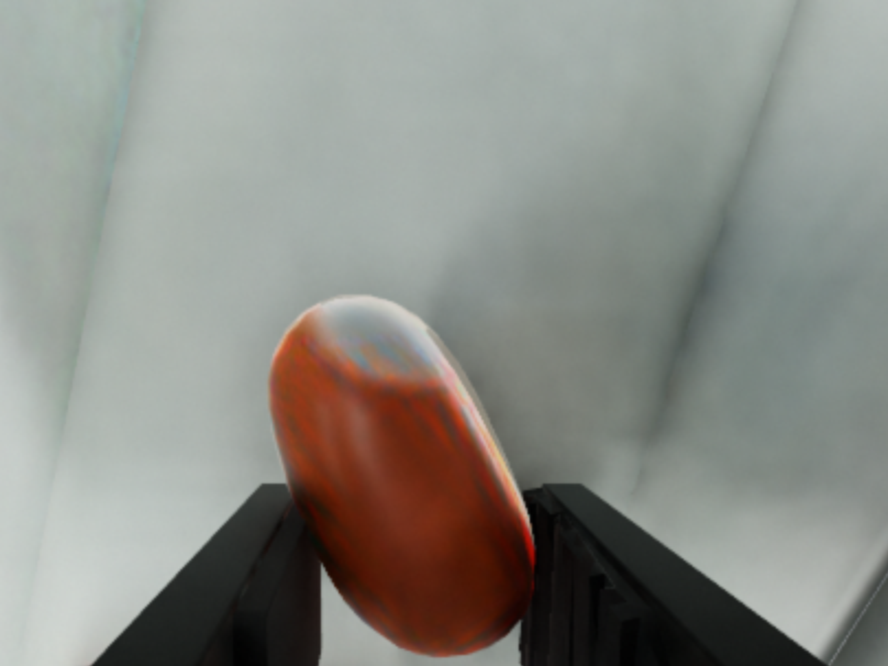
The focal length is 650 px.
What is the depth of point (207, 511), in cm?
12.2
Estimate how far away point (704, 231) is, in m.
0.117
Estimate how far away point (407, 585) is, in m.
0.083
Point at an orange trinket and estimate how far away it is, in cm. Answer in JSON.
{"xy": [381, 414], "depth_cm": 7.6}
